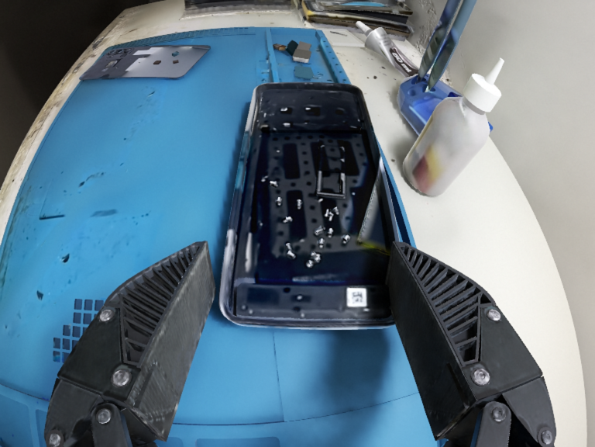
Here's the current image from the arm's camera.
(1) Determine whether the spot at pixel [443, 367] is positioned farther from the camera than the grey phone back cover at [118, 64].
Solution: no
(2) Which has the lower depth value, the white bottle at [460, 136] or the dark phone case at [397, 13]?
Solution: the white bottle
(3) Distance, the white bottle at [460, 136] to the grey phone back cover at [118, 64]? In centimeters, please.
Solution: about 33.0 centimeters
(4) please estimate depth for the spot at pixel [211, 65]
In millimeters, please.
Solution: about 227 millimeters
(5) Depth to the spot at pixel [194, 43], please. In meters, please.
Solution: about 0.252 meters
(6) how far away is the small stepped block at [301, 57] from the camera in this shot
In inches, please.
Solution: about 9.2 inches
